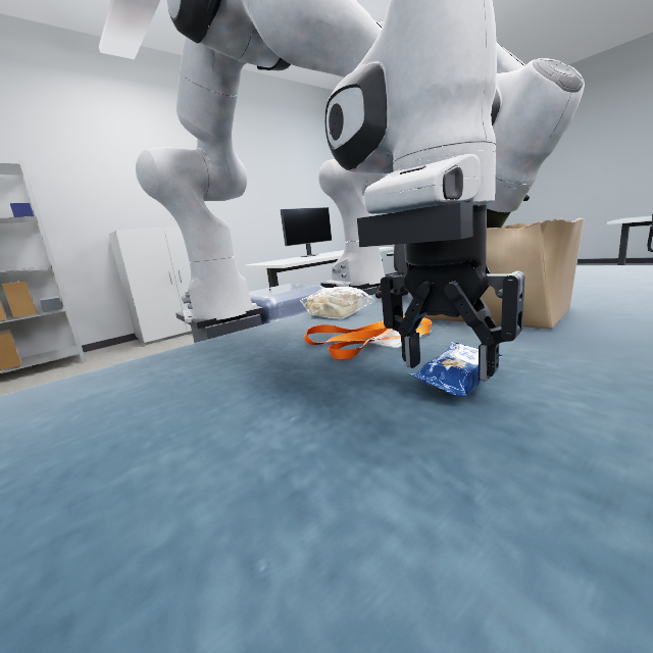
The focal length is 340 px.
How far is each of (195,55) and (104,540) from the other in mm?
736

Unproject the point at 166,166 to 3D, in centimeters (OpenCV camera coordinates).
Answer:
(-32.9, -32.9, 69.7)

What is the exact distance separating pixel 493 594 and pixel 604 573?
0.185 feet

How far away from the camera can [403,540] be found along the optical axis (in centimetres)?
19.5

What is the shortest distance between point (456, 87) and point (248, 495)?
1.120ft

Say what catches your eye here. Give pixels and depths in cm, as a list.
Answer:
- bread bag [351, 302]: 68.3 cm
- orange lanyard [368, 333]: 56.7 cm
- blue snack packet [451, 362]: 35.3 cm

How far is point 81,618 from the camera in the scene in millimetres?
171

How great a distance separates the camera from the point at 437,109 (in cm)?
26.8

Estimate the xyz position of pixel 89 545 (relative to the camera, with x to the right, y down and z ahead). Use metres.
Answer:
(-0.151, 0.139, 0.215)

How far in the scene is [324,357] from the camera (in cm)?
50.2

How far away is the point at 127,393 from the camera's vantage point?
452 millimetres

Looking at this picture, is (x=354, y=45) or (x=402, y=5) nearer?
(x=402, y=5)

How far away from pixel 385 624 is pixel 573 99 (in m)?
0.57

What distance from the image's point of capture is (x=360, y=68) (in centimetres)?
31.6

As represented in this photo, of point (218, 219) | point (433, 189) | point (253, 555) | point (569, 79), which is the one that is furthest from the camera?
point (218, 219)

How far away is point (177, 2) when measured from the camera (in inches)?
19.11

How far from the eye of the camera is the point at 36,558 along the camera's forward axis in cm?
21.0

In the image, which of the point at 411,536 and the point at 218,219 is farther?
the point at 218,219
